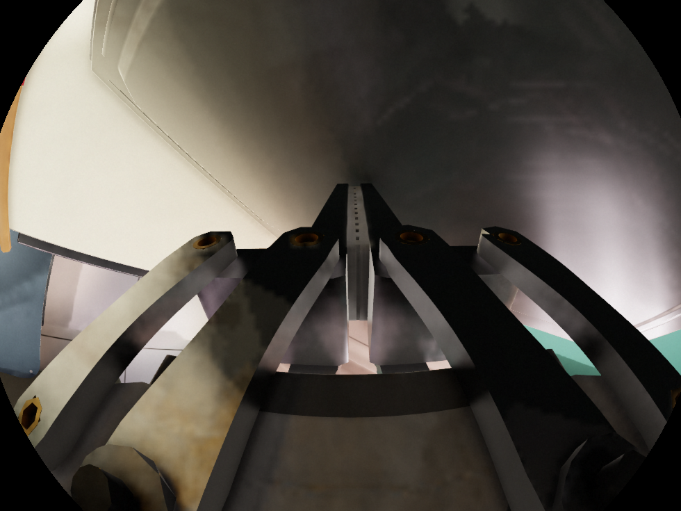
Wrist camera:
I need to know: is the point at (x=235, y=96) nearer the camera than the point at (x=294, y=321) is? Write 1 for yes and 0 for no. 0
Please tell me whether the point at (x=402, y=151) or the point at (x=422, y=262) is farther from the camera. The point at (x=402, y=151)
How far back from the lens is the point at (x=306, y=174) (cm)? 11.8 cm
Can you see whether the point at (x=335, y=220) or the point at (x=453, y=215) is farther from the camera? The point at (x=453, y=215)
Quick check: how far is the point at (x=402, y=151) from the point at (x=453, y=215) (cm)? 3.5 cm
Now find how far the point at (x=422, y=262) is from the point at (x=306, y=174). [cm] 9.7 cm
